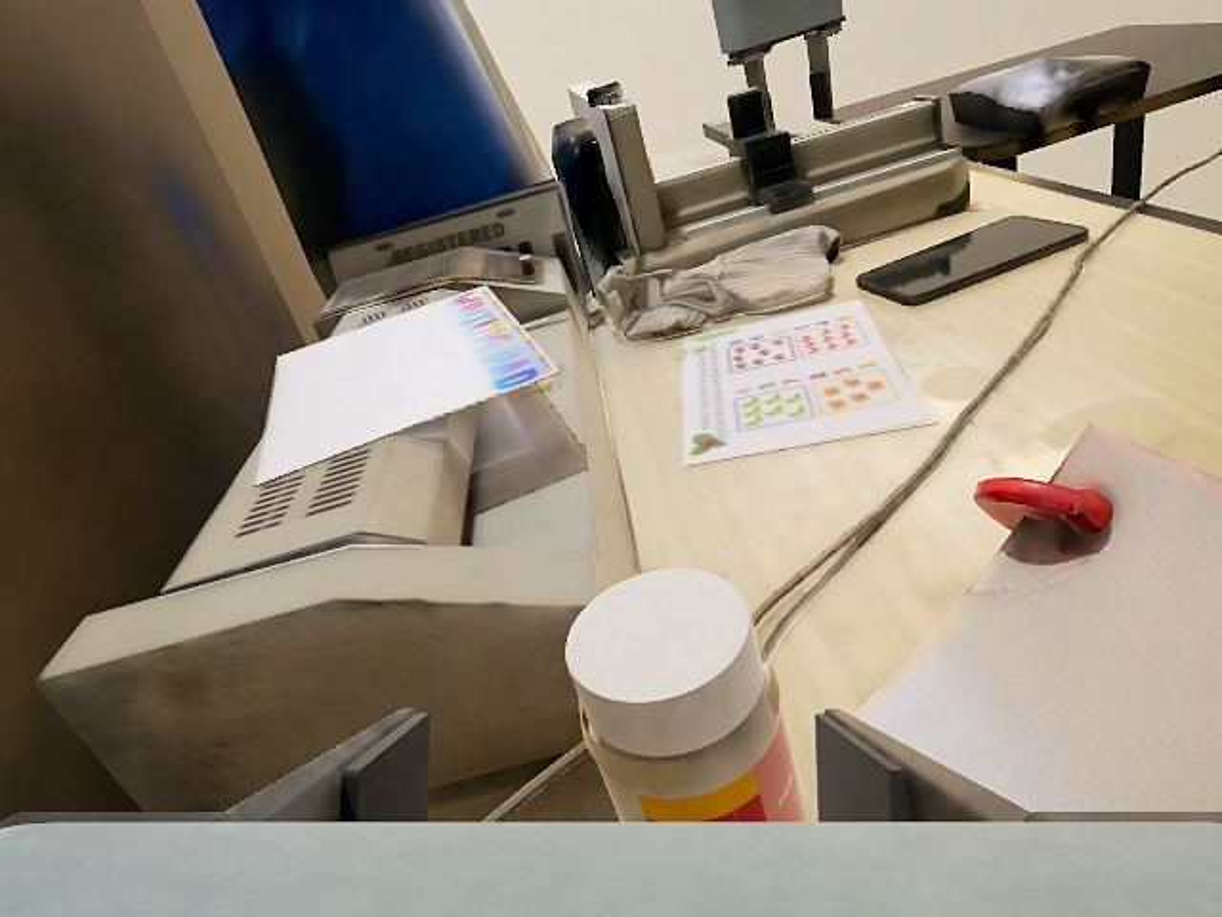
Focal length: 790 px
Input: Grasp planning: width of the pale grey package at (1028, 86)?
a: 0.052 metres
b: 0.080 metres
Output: b
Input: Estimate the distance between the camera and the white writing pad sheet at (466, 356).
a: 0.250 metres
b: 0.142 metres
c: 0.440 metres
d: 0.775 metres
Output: c
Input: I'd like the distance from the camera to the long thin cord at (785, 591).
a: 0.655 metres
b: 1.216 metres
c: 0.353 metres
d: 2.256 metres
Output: c
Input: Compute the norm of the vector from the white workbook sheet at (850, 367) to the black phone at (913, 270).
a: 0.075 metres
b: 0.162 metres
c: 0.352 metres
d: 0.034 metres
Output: b
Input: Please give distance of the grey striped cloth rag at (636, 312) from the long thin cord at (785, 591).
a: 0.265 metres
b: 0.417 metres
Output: b
